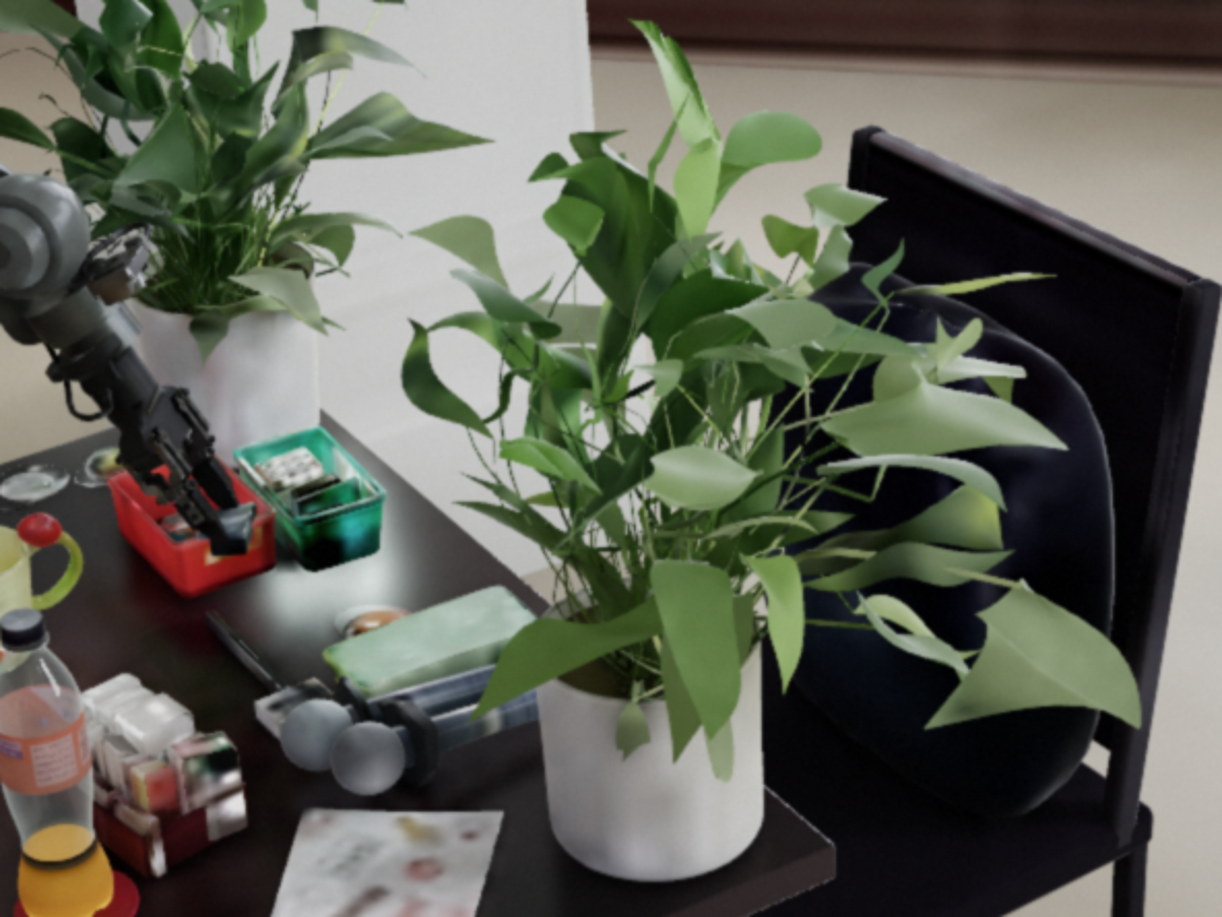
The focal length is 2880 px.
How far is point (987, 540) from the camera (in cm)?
182.7
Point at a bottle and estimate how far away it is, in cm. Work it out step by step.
Location: (29, 703)
Opposite edges: (2, 789), (92, 774)
Apparent span = √((92 - 2)² + (789 - 774)²) = 91 px
Actual span ≈ 6.2 cm
Distance = focal length · actual span / apparent span = 2880 · 6.2 / 91 = 196.2 cm
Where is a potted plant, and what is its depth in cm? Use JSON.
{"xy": [601, 674], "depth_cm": 200.5}
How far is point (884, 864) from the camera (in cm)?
249.9
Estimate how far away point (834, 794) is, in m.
2.592
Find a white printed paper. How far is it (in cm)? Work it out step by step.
Location: (378, 882)
Opposite edges: (276, 896), (476, 908)
Apparent span = √((476 - 276)² + (908 - 896)²) = 200 px
Actual span ≈ 14.4 cm
Distance = focal length · actual span / apparent span = 2880 · 14.4 / 200 = 207.4 cm
